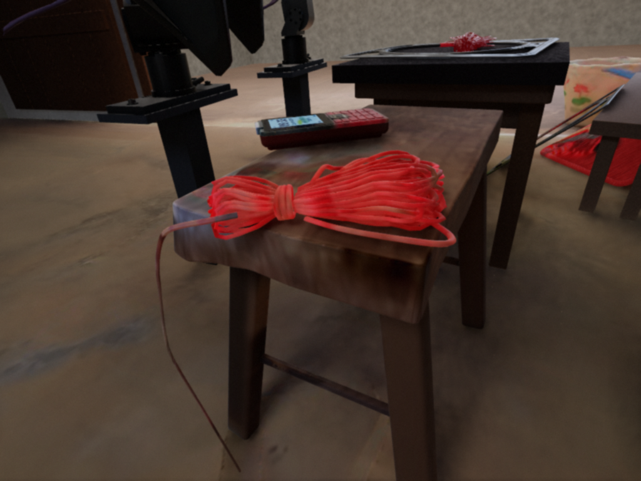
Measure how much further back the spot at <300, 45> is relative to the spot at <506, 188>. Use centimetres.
It's 33.0cm deeper.
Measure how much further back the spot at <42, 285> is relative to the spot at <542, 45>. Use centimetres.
It's 14.7cm deeper.
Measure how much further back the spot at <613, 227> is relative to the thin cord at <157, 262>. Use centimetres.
It's 56.1cm deeper.
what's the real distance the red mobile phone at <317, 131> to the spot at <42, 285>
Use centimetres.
My estimate is 70.2cm.
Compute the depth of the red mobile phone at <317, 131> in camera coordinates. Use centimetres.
Roughly 33.4cm.
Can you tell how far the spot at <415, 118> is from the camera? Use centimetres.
Estimated at 41.5cm.
